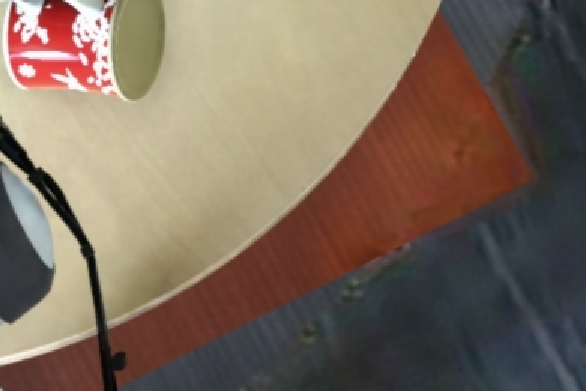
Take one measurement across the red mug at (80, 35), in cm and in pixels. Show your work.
True span: about 12.8 cm
Edge pixels: (4, 30), (165, 41)
Apparent span = sqrt((165 - 4)^2 + (41 - 30)^2) = 161 px
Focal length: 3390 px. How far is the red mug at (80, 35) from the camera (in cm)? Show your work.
Distance from the camera = focal length * true span / apparent span = 3390 * 12.8 / 161 = 269.5 cm
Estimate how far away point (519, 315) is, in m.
3.326
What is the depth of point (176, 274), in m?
2.597
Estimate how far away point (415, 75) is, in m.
3.396
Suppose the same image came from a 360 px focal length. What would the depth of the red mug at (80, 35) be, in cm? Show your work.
Distance from the camera = focal length * true span / apparent span = 360 * 12.8 / 161 = 28.6 cm
